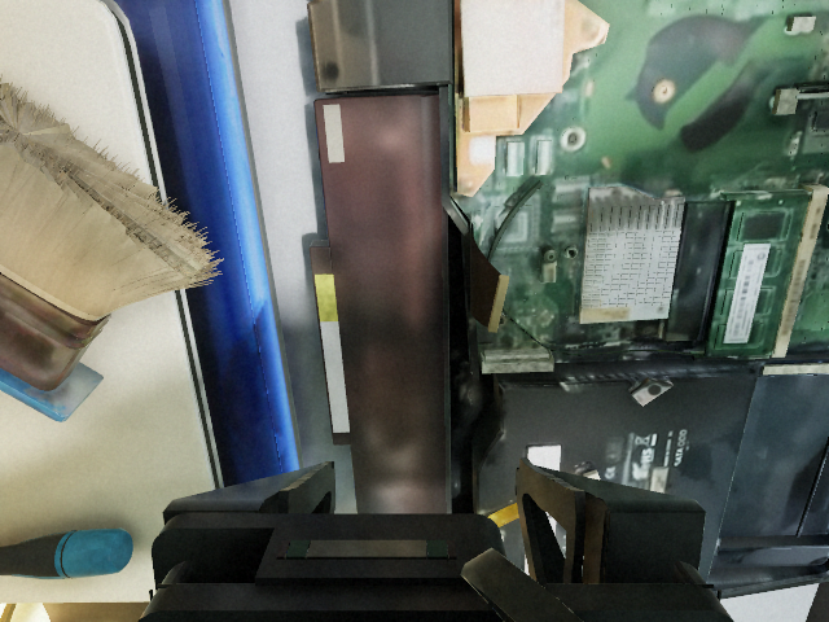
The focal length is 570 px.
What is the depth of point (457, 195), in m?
0.217
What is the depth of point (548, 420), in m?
0.241
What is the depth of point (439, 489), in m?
0.264
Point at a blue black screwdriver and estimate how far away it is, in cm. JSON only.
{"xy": [34, 556], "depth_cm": 22.7}
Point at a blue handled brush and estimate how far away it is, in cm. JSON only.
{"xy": [62, 226], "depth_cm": 15.7}
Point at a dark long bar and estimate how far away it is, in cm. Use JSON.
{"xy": [397, 222], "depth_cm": 20.9}
